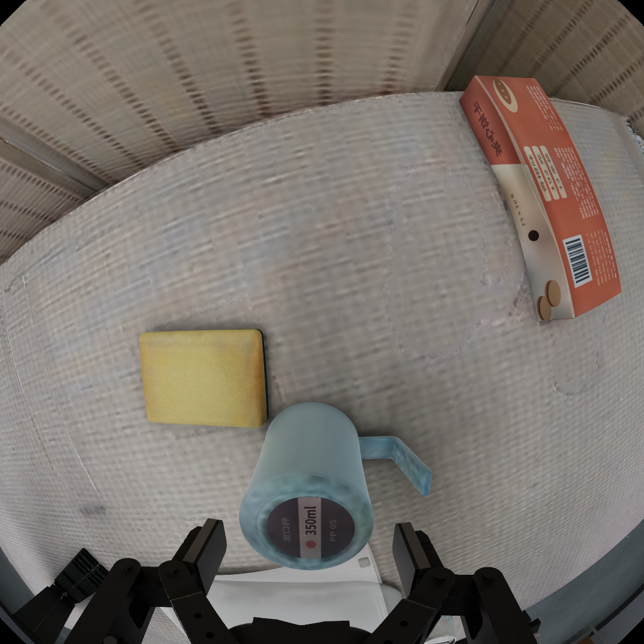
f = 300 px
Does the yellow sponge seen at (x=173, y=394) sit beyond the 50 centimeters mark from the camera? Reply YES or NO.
NO.

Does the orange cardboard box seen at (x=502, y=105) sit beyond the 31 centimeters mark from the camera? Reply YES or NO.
NO.

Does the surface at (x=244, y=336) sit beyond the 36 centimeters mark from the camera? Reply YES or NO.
NO.

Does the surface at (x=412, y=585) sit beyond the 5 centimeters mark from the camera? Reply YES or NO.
YES.

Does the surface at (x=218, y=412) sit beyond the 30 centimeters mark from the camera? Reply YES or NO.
NO.

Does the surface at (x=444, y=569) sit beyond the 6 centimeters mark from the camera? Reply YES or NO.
YES.

